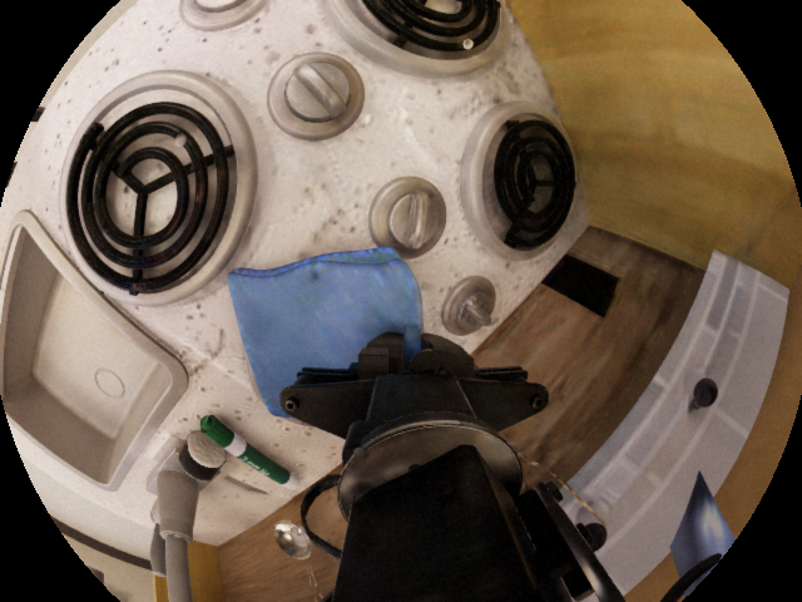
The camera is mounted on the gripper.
Q: Is the green marker at pixel (x=268, y=464) to the gripper's left or to its right?
A: left
Q: After a 5 cm push forward along its pointing axis, is the end effector still shy of the green marker at pixel (x=268, y=464)?
A: no
Q: In the wrist camera image, does the gripper need to move up or down to point straight at the green marker at pixel (x=268, y=464)?
A: down
